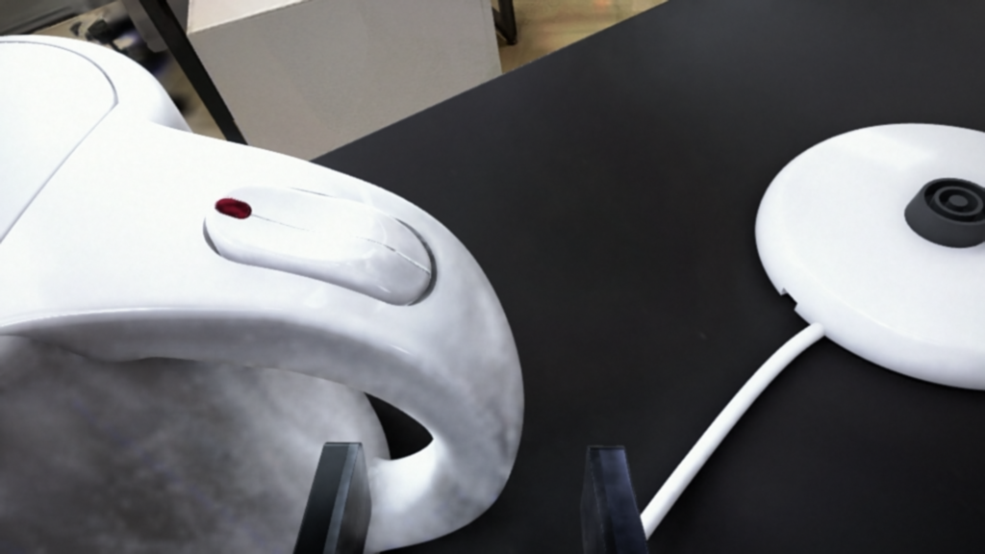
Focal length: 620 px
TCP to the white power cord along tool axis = 4.6 centimeters.
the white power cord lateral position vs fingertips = Right by 5.8 centimeters.
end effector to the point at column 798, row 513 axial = 4.3 centimeters.
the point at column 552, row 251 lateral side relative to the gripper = Right.
